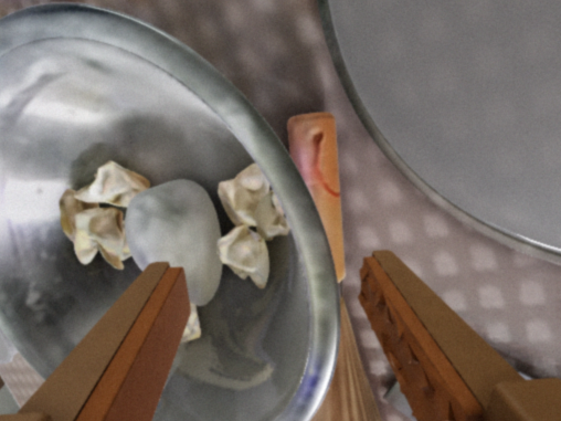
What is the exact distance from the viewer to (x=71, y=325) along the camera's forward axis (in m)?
0.226

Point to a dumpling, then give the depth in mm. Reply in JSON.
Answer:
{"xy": [254, 260], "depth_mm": 190}

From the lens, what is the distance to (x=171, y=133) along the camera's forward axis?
0.206m

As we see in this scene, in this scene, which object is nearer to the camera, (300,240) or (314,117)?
(300,240)

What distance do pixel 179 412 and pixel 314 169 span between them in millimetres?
185

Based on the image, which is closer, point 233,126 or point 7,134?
point 233,126

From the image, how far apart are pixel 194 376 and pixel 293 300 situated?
10.3 centimetres

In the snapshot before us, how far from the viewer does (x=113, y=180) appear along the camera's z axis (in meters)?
0.210

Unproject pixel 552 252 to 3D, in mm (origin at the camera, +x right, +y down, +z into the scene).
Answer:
(132, 20, 141)

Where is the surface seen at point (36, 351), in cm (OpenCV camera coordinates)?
(-17.6, 10.2, 21.0)

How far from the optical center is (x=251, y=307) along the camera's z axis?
228 millimetres

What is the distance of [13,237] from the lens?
0.208 meters

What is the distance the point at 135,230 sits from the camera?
7.03 inches

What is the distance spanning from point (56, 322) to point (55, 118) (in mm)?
151

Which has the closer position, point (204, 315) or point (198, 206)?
point (198, 206)

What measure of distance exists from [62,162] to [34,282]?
0.093 metres

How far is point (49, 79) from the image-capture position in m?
0.151

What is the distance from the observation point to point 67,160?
0.696 feet
